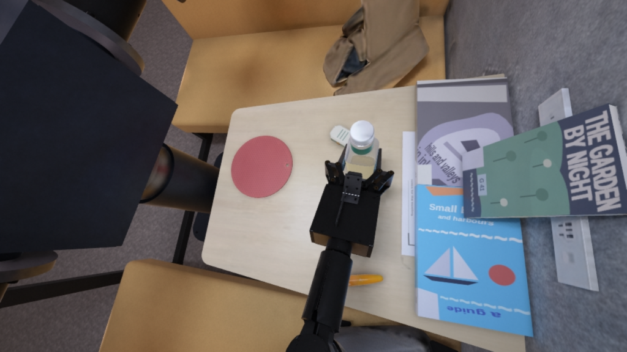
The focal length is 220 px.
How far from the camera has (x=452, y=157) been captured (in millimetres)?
476

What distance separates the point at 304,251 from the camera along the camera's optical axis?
0.513 metres

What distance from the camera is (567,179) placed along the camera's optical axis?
29.4 cm

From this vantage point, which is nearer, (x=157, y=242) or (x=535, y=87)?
(x=535, y=87)

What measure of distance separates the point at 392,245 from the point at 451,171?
0.676 ft

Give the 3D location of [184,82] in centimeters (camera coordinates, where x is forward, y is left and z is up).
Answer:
(115.9, 68.8, 50.2)

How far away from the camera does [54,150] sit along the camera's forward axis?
0.302 m

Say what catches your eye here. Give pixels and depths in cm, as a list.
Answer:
- green book [510, 172]: 36.5 cm
- blue book [480, 288]: 40.7 cm
- orange pen [360, 279]: 45.6 cm
- grey book [438, 118]: 50.5 cm

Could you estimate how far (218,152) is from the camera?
150.2cm

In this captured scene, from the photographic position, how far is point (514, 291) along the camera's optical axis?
0.396 metres

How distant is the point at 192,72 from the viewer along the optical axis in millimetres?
1165

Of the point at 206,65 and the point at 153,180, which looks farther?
the point at 206,65

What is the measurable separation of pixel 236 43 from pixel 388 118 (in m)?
1.012

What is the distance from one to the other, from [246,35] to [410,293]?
52.37 inches

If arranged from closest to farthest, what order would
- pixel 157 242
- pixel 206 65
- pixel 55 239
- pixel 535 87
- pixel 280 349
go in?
pixel 55 239, pixel 535 87, pixel 280 349, pixel 206 65, pixel 157 242

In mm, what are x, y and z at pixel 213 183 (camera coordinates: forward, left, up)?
(640, 295, -21)

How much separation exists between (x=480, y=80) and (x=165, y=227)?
1.748m

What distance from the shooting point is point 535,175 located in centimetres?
33.0
